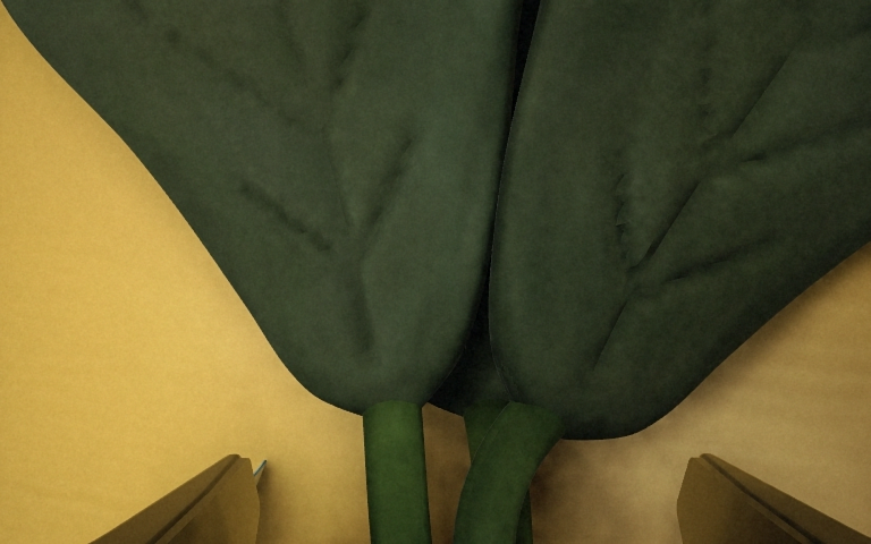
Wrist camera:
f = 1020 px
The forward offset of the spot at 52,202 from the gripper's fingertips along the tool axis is 4.9 cm.
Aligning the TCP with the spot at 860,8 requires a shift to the right.
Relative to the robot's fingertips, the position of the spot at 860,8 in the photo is higher.
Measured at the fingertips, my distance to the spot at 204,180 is 4.9 cm.
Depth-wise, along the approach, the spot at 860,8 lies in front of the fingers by 2.3 cm.
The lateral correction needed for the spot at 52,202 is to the left.
